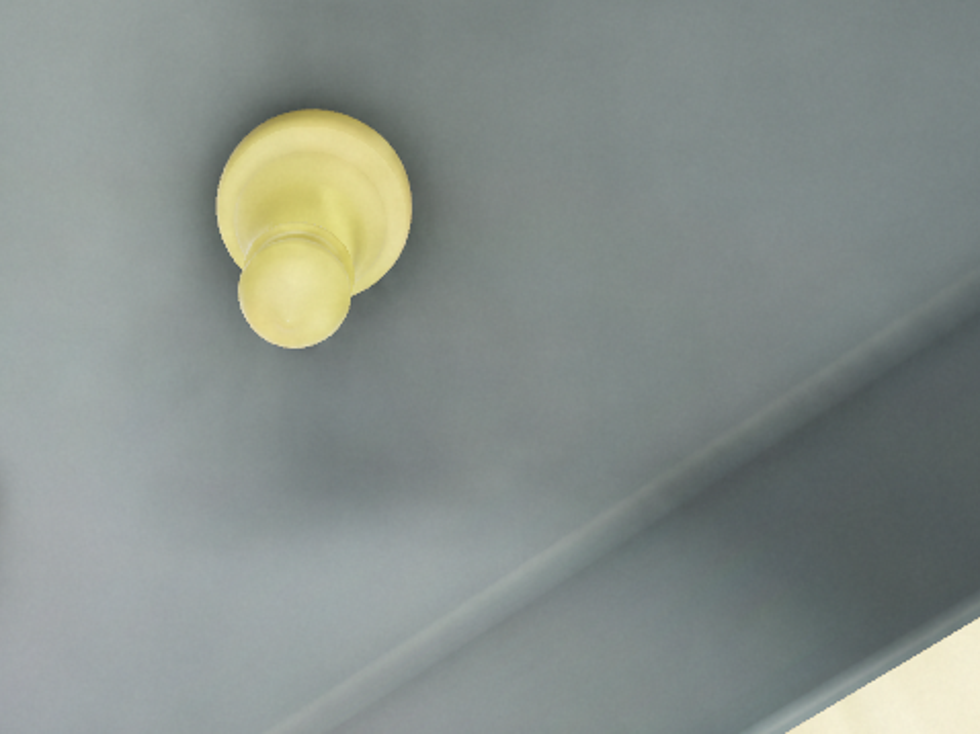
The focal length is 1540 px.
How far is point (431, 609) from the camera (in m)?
0.197
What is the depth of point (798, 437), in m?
0.184
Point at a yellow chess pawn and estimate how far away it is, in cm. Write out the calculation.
Position in the image: (275, 218)
Opposite edges: (227, 248), (411, 198)
Size in the image = √((411 − 227)² + (248 − 198)²) = 191 px
Actual size ≈ 2.1 cm
Depth = focal length × actual size / size in the image = 1540 × 2.1 / 191 = 16.9 cm
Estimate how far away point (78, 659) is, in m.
0.199
